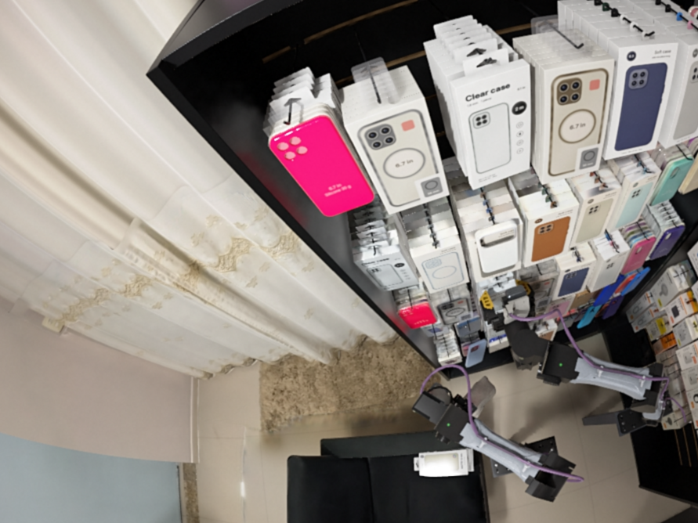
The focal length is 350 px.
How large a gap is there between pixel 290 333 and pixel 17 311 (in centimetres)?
137.1

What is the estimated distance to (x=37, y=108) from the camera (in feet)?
1.552

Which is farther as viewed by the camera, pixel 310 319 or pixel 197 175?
pixel 310 319

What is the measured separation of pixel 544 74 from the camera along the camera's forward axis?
0.297 metres

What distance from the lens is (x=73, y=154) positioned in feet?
1.931

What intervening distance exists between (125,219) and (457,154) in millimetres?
865

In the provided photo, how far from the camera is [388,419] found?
70.68 inches

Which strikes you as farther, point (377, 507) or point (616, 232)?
point (377, 507)

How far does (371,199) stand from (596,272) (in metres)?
0.698

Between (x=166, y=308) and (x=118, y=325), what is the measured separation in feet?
1.501

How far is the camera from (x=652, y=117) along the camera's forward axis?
0.327m

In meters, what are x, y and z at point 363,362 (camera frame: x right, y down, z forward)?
(0.083, 0.587, 1.982)

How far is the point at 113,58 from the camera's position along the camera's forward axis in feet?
1.473

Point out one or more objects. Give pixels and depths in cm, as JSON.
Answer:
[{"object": "curtain", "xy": [56, 292], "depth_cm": 116.9}]

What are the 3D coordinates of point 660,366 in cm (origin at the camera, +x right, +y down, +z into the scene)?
(62.5, 22.3, 49.2)

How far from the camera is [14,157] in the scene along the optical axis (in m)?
0.527

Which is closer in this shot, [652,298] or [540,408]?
[652,298]

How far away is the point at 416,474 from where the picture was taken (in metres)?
1.223
